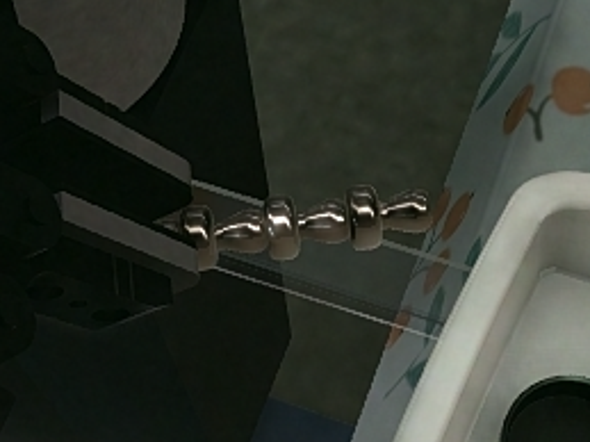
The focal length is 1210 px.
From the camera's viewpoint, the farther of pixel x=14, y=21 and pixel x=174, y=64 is pixel x=174, y=64.
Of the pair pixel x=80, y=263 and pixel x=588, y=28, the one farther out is pixel x=588, y=28.
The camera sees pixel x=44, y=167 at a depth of twenty-one centimetres.
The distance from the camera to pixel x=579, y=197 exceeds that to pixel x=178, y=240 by four centimetres.
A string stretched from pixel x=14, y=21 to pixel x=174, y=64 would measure thirty-four centimetres.
